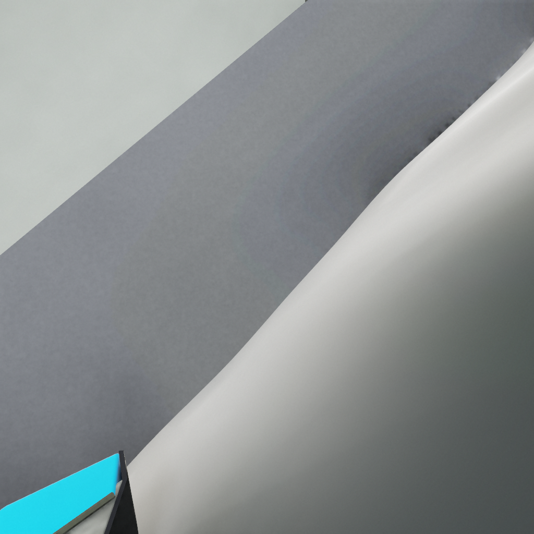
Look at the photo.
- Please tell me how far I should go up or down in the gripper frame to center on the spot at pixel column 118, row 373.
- 5.3 centimetres down
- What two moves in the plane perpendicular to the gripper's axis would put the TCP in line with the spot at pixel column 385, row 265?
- 3.0 centimetres to the right, 2.7 centimetres up
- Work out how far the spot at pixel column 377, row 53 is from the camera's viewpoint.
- 27.6 centimetres
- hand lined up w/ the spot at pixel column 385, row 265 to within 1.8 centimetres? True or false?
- false
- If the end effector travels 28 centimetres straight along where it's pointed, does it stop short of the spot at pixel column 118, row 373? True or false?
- false
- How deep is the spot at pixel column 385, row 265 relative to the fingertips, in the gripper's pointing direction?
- 5.2 centimetres
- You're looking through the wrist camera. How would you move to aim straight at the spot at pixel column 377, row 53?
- 6.5 centimetres to the right, 10.8 centimetres up
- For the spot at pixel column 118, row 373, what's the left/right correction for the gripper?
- 7.6 centimetres to the left
